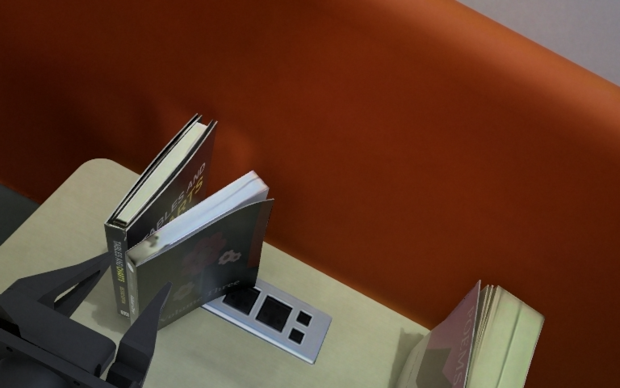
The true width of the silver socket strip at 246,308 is 68 millimetres.
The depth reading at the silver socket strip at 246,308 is 590 millimetres.
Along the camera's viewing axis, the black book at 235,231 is 469 millimetres out.
